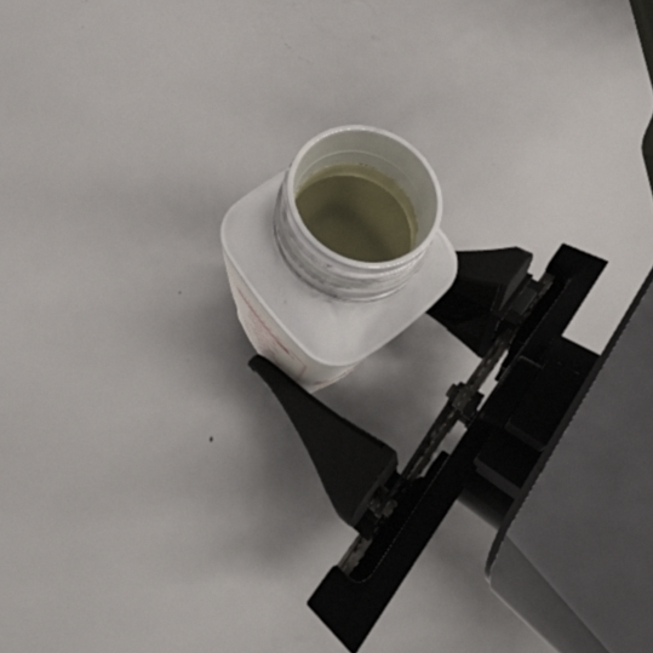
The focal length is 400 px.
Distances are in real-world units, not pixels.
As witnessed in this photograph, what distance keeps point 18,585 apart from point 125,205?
18.3 centimetres

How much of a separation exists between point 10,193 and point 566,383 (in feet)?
0.875

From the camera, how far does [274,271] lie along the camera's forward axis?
101 millimetres

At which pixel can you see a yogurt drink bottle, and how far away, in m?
(321, 218), 0.152 m

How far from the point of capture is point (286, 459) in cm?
19.8

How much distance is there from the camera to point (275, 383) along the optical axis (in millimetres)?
149

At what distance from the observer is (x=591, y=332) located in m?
0.238

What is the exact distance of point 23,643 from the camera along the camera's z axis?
0.168 metres

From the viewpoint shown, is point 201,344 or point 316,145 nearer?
point 316,145

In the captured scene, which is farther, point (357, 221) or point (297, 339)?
point (357, 221)

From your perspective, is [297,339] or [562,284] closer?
[297,339]

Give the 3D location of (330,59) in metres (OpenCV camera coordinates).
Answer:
(0.003, -0.176, 0.260)

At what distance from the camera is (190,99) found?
0.239 meters

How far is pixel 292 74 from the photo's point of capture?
9.98 inches

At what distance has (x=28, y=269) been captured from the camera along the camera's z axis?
204mm

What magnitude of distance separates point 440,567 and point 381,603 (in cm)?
10.2

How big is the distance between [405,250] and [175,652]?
195mm

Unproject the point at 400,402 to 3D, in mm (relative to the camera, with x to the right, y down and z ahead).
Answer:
(40, 41, 212)
